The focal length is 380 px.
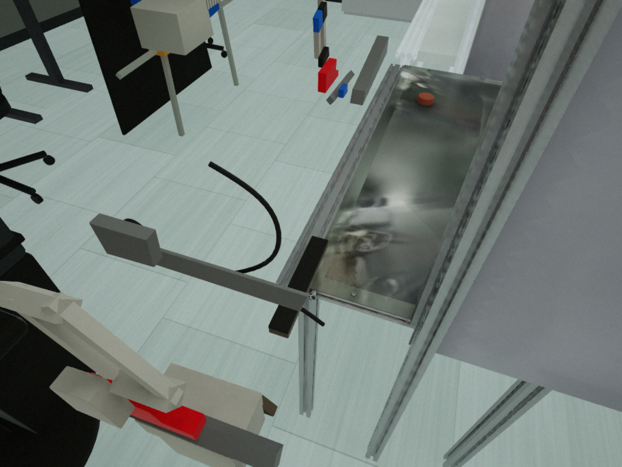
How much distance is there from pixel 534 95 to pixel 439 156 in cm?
80.7

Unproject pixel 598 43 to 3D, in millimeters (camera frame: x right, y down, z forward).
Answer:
(235, -155, 312)

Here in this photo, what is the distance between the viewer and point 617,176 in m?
0.416

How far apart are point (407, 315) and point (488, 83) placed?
1157 mm

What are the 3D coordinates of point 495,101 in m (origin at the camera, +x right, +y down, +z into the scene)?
(0.207, -0.147, 0.426)

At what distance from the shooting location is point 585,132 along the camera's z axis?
396 mm

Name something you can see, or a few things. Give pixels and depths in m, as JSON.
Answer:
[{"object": "black wire", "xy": [231, 175], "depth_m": 0.392}]

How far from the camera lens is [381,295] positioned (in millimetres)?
786

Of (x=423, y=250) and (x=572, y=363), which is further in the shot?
(x=423, y=250)

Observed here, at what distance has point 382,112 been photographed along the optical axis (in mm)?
1317

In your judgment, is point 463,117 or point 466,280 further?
point 463,117

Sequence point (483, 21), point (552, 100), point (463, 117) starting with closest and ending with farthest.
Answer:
point (552, 100) → point (463, 117) → point (483, 21)

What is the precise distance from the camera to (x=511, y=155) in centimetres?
40.0

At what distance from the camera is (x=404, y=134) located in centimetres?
121.5

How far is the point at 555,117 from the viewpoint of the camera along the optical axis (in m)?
0.360

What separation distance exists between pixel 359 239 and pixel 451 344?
300 mm

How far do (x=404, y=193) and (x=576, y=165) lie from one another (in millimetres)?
595

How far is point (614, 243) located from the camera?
1.547 ft
